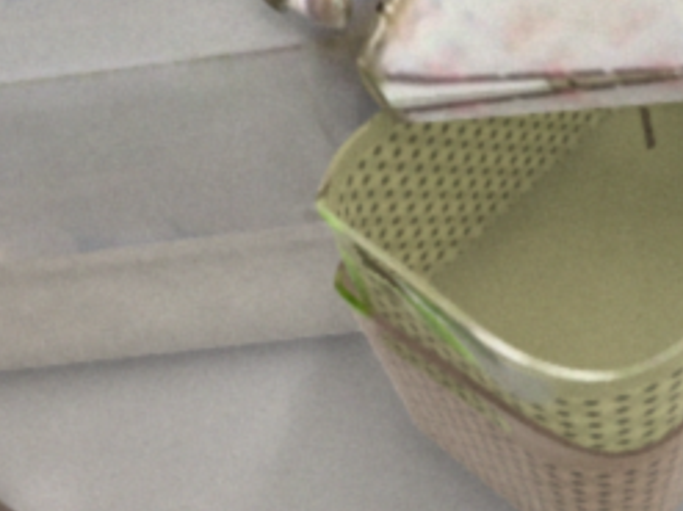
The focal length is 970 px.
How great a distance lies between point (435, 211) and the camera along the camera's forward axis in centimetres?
29.9

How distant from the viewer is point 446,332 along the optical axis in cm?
22.6

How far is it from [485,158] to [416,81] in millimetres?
63

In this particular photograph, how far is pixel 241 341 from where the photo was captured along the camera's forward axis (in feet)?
1.204

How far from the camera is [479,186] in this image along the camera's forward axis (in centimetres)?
30.9

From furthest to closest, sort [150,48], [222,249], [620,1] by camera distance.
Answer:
[222,249] → [150,48] → [620,1]

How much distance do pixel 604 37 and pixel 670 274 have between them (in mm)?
93

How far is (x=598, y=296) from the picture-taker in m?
0.297

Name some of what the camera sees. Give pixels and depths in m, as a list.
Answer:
- basket (629,490): 0.242 m
- phone (479,4): 0.256 m

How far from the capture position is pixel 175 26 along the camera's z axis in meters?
0.301

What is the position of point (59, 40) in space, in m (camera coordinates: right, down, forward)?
(-0.084, -0.065, 0.307)

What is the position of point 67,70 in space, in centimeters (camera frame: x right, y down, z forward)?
(-7.8, -5.4, 29.4)

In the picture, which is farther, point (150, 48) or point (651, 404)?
point (150, 48)

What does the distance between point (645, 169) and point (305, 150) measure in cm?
11.7

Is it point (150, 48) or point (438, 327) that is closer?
point (438, 327)

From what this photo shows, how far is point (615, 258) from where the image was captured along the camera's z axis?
30.4 cm

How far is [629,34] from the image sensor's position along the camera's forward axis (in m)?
0.234

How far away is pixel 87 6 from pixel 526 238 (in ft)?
0.519
